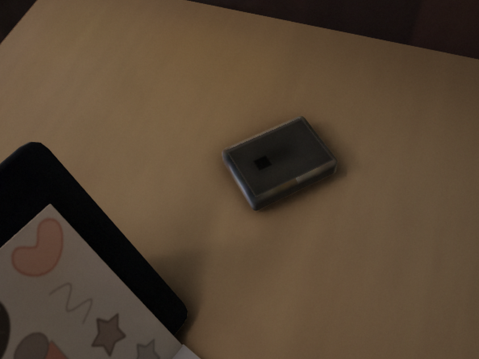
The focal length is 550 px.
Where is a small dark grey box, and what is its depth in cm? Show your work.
Location: (261, 172)
Opposite edges: (235, 182), (321, 140)
Size in the image = sqrt((321 - 235)^2 + (182 - 140)^2) = 96 px
Actual size ≈ 8.7 cm
Distance from the camera = focal length * actual size / size in the image = 550 * 8.7 / 96 = 49.8 cm
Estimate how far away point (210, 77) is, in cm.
57.4
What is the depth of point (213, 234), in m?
0.467
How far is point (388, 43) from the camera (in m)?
0.593
